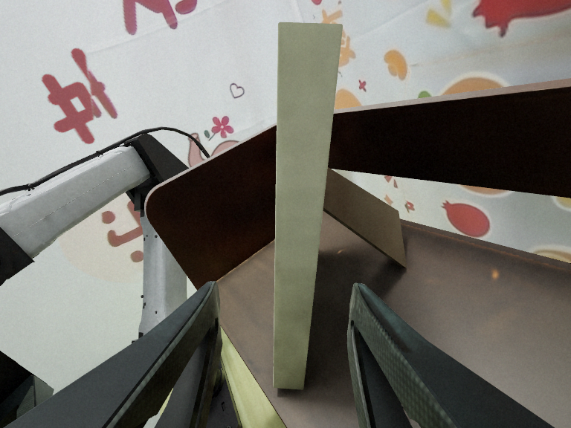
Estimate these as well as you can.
Distance-wise, which is closer to the fingertips: point (50, 235) or point (203, 162)?
point (203, 162)

gripper has to go right for point (162, 211)?
Nope.

Point (162, 211): still ahead of the fingertips after they advance 40 cm in the direction they face?
Nope.

